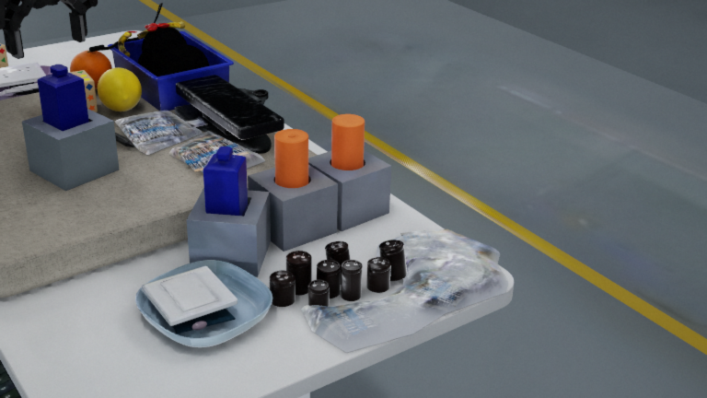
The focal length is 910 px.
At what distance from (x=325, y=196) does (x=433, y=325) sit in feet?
0.802

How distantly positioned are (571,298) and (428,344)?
0.435 meters

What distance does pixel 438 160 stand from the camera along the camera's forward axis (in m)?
3.060

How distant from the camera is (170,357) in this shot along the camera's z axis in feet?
3.353

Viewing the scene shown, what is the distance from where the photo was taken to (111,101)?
57.06 inches

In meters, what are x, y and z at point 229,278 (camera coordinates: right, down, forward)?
(-0.155, 0.100, 1.142)

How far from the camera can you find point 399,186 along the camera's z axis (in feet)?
9.485

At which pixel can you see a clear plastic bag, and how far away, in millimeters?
(446, 263), 1168 millimeters

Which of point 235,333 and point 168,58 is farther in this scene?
point 168,58

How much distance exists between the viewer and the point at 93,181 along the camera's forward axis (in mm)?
1273

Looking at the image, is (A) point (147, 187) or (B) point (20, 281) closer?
(B) point (20, 281)

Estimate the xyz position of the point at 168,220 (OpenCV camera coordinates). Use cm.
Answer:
(-24.3, 2.9, 120.1)

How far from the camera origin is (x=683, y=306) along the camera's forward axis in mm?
2351

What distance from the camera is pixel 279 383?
987mm

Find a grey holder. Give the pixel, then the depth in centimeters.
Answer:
[293, 228], 121.4 centimeters

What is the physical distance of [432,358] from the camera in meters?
2.138

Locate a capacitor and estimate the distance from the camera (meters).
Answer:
(285, 287), 1.097 meters

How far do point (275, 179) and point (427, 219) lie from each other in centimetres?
23.2

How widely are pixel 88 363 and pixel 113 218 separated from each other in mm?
235

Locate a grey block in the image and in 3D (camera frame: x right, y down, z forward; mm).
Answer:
(86, 141), at (-364, -79, 1244)

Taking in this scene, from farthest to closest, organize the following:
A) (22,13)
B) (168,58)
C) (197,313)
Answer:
(168,58) > (22,13) > (197,313)
